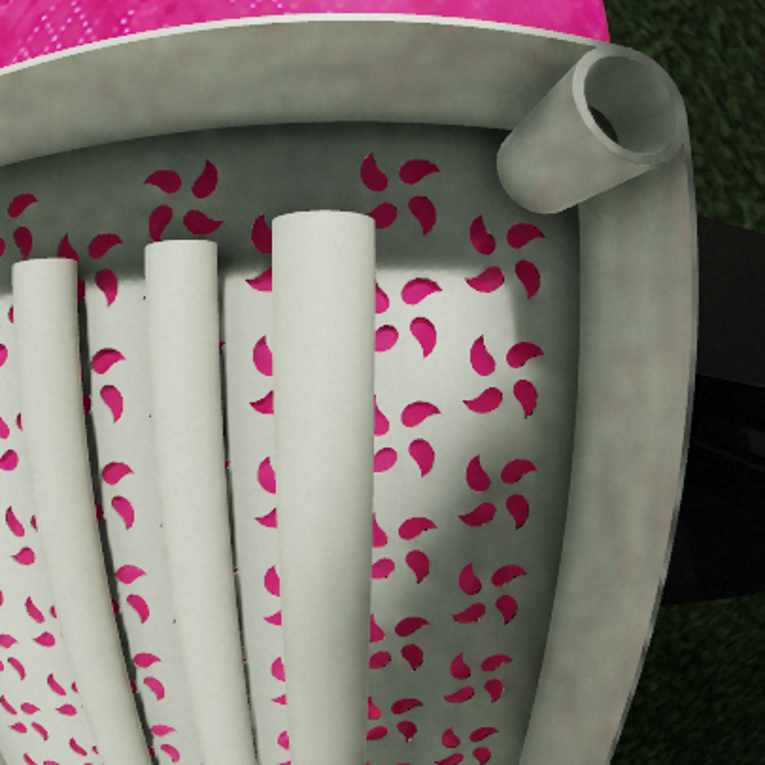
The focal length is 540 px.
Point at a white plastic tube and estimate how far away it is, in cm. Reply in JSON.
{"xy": [318, 467], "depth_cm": 8.6}
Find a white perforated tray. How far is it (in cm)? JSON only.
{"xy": [584, 157], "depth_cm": 8.3}
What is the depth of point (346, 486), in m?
0.088
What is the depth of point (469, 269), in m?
0.128
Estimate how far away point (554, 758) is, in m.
0.133
